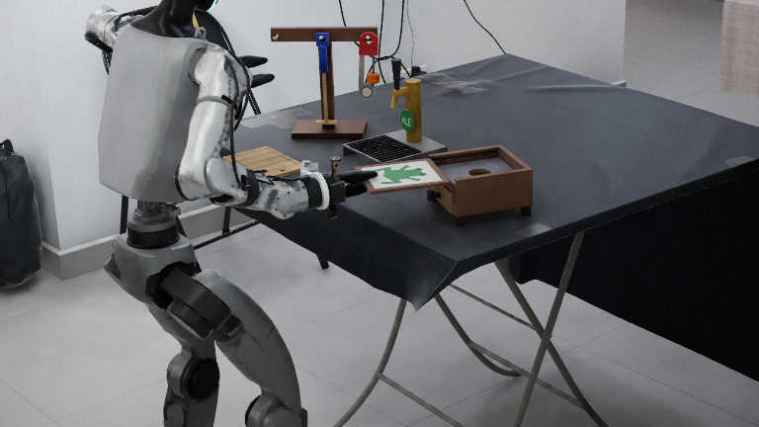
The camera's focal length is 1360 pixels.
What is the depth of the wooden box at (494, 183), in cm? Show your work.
Real span ≈ 18.7 cm
Edges: (427, 193), (532, 178)
Span in the image = √((532 - 427)² + (193 - 178)²) = 106 px
Distance = focal length · real span / span in the image = 1360 · 18.7 / 106 = 239.9 cm
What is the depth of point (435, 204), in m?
2.477
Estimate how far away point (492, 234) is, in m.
2.336
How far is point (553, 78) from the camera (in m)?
3.186
